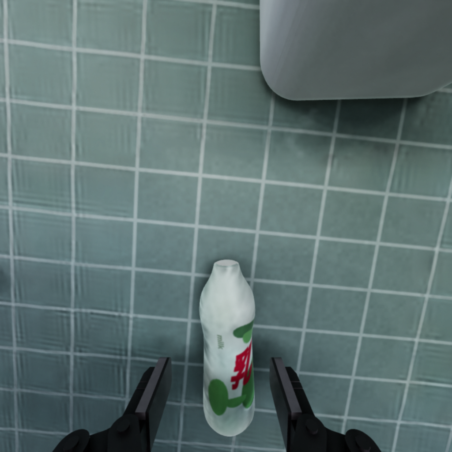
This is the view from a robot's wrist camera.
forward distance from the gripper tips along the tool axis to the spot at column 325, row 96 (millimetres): 17
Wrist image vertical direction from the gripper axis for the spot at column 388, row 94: up
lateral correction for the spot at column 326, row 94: right
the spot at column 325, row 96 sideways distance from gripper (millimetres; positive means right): 69
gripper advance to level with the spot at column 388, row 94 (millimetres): 17
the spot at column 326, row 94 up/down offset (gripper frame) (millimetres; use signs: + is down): -179
